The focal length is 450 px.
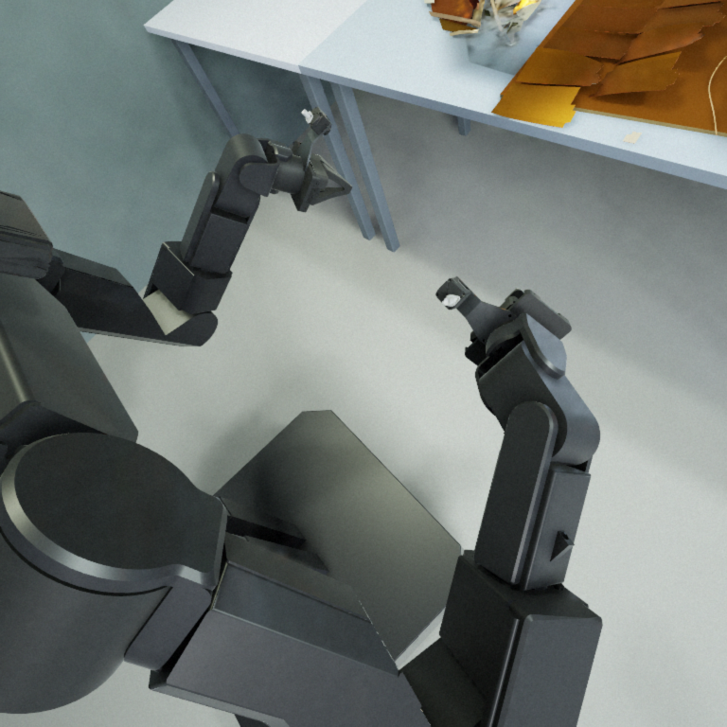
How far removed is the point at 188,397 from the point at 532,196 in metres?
1.504

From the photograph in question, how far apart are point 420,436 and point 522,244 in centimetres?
79.1

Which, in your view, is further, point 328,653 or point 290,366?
point 290,366

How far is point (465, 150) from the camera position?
1919 millimetres

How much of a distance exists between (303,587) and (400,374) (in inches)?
47.85

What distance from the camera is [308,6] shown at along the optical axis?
4.290ft

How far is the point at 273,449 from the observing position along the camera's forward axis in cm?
125.5

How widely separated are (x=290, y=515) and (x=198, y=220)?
2.500ft

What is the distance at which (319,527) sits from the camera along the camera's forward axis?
44.10 inches

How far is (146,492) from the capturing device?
11.38 inches

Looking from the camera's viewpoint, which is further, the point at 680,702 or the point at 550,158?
the point at 550,158

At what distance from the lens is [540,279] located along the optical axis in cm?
153.7

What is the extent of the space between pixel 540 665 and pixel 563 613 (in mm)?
42

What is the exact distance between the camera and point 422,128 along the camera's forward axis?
6.763 ft

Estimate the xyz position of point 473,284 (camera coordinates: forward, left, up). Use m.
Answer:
(1.603, -0.389, 0.279)

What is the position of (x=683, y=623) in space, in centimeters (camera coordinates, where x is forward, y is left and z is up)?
(103.1, -72.8, -59.0)

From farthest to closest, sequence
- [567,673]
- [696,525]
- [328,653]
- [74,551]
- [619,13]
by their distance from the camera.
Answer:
[696,525], [619,13], [567,673], [328,653], [74,551]

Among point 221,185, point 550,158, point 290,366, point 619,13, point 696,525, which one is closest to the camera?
point 221,185

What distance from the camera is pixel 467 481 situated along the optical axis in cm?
130.4

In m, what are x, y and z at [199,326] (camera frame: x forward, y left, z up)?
(0.823, 0.297, 0.068)

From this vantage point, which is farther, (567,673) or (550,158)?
(550,158)

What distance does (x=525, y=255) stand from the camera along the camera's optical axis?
1599 mm

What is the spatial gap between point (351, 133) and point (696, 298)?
1.139 m
